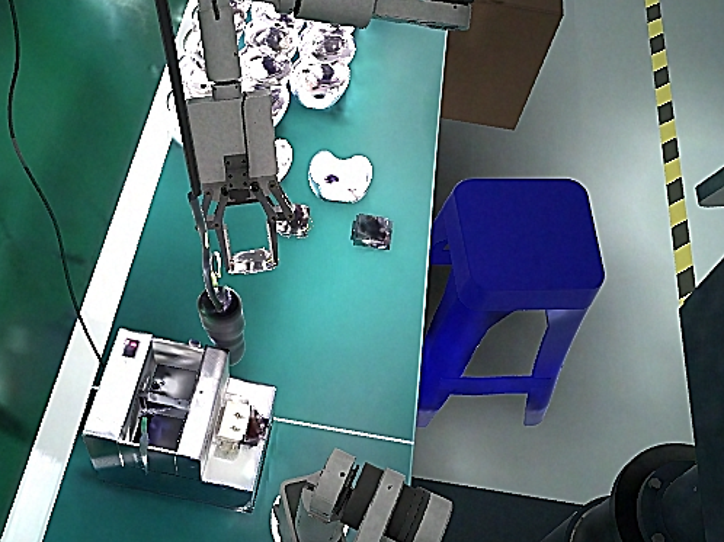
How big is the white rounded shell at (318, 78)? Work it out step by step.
Physical span: about 7.5 cm
Edge pixels: (314, 107), (321, 62)
Apparent span = sqrt((321 - 314)^2 + (107 - 62)^2) = 46 px
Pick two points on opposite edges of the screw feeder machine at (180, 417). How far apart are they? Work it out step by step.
Physical span: about 20.3 cm
Edge pixels: (94, 400), (270, 436)
Apparent span = sqrt((270 - 94)^2 + (436 - 400)^2) = 180 px
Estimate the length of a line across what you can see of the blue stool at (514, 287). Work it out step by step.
Physical span: about 45.4 cm
Edge pixels: (506, 393), (523, 178)
Apparent span = sqrt((523 - 506)^2 + (393 - 178)^2) = 216 px
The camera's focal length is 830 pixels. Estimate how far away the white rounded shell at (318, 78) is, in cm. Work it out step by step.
Depth = focal length * physical span / apparent span = 830 * 7.5 / 46 = 135.3 cm
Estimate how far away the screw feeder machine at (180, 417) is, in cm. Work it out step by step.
Depth = focal length * physical span / apparent span = 830 * 20.3 / 180 = 93.6 cm
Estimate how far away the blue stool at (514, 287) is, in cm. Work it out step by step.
Depth = focal length * physical span / apparent span = 830 * 45.4 / 216 = 174.5 cm
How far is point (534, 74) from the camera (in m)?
2.195
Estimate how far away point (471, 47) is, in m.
2.148
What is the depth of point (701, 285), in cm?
69.7
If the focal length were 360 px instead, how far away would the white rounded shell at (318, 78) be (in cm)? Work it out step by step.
Depth = focal length * physical span / apparent span = 360 * 7.5 / 46 = 58.7 cm
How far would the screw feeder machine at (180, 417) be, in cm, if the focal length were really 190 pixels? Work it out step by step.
Depth = focal length * physical span / apparent span = 190 * 20.3 / 180 = 21.4 cm
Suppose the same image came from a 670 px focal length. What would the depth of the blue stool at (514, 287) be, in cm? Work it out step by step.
Depth = focal length * physical span / apparent span = 670 * 45.4 / 216 = 140.8 cm
